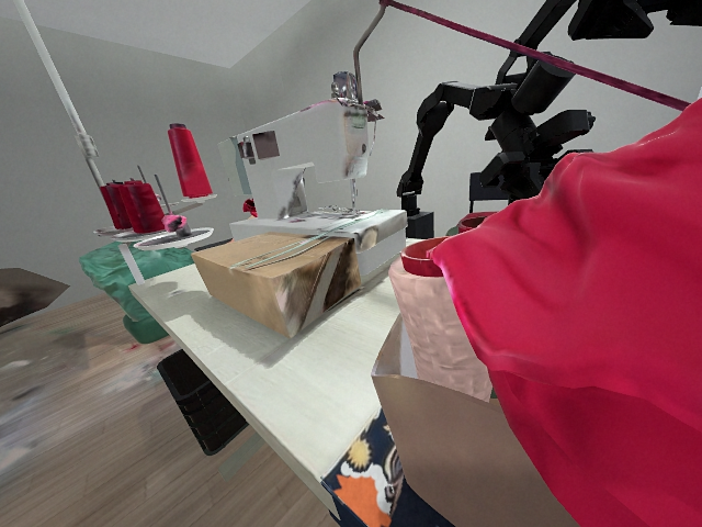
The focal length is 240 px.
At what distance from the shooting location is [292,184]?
619 millimetres

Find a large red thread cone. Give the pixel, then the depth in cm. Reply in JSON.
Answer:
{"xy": [193, 182], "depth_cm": 74.0}

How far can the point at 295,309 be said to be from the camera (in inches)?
12.16

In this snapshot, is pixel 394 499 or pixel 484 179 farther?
pixel 484 179

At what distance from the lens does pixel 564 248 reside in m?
0.081

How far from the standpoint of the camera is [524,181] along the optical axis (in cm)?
39.4

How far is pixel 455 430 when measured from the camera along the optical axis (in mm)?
106

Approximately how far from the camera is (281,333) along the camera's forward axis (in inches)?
12.51

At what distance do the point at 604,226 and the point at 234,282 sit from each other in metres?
0.361

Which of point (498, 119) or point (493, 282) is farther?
point (498, 119)

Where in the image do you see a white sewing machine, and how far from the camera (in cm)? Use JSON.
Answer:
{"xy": [274, 183], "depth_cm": 58.0}

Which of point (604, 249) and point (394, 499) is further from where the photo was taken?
point (394, 499)

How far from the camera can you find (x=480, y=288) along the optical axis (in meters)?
0.074

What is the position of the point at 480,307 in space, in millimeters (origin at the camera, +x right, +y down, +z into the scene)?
(38, 13, 68)

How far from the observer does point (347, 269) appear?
0.389 metres

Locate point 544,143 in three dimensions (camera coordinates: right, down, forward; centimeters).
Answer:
(30.9, -19.1, 37.6)

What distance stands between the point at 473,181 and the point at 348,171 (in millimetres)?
1509

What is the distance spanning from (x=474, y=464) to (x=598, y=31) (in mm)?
616

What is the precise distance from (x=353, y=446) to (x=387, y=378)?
8.9cm
